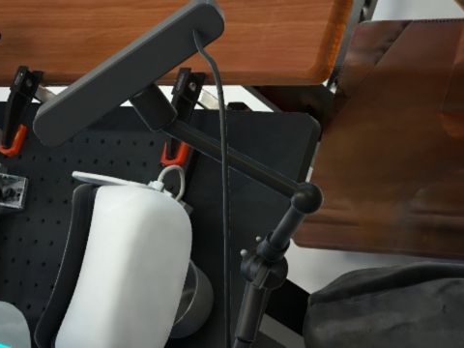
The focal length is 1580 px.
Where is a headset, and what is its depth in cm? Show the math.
Location: (92, 304)
Endpoints: (63, 253), (184, 282)
Apparent size = √((184 - 63)² + (282 - 253)²) = 124 px
True size ≈ 12.2 cm
Distance = focal length · true size / apparent size = 1580 · 12.2 / 124 = 155.5 cm
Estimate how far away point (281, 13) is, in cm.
170.2
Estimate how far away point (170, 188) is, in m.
1.704
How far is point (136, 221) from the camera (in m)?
1.506
